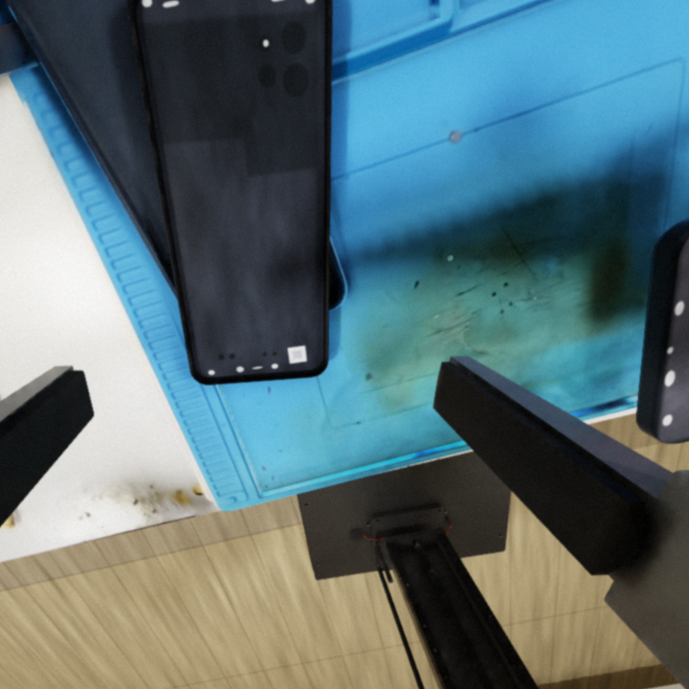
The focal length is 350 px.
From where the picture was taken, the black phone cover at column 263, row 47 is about 14.4 centimetres away.
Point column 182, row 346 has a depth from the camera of 18.2 centimetres.
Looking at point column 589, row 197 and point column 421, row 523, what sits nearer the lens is point column 589, row 197.
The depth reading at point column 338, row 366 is 21.4 centimetres.
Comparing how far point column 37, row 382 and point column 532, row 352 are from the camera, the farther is point column 532, row 352.
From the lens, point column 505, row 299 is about 22.7 centimetres away.
